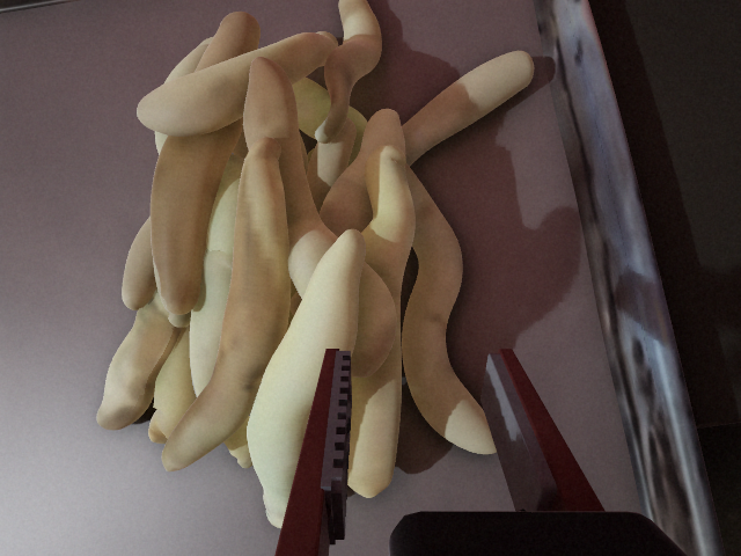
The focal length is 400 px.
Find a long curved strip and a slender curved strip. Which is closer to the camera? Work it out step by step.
Long curved strip: at (422, 342), depth ≈ 20.6 cm
Slender curved strip: at (235, 379), depth ≈ 17.4 cm
Depths: 17.4 < 20.6
Answer: slender curved strip
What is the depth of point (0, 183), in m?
0.286
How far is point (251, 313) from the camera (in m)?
0.168
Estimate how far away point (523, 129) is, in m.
0.249
